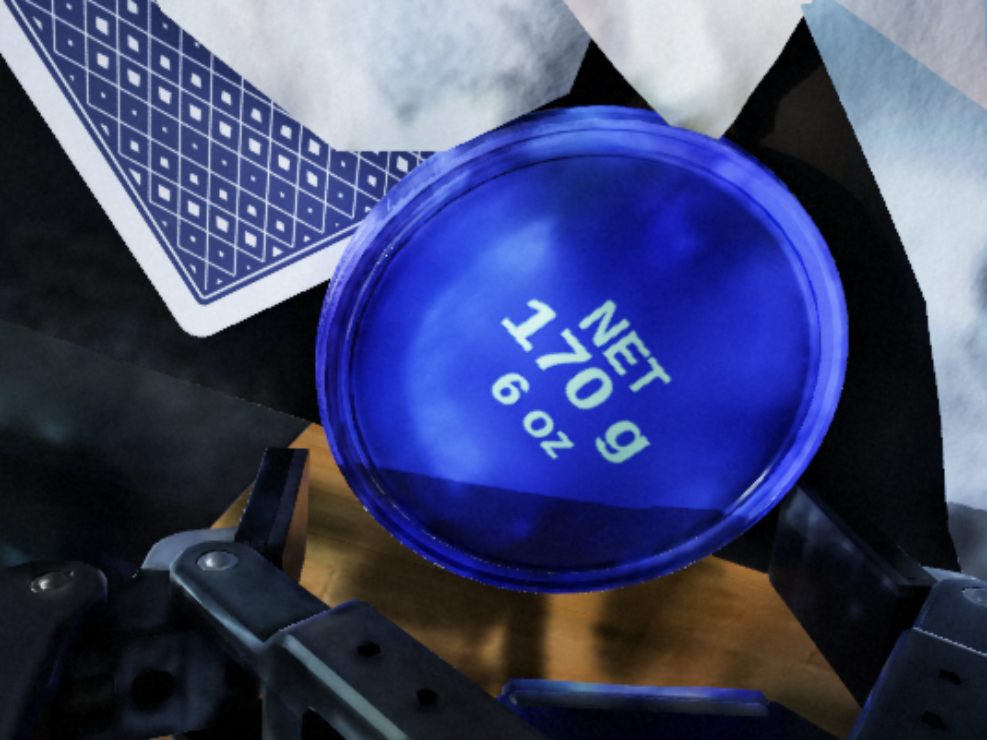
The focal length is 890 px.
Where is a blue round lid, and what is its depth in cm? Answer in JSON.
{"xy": [500, 294], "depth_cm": 13.9}
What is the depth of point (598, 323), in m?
0.142
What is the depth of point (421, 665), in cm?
8.9
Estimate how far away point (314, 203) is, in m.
0.139
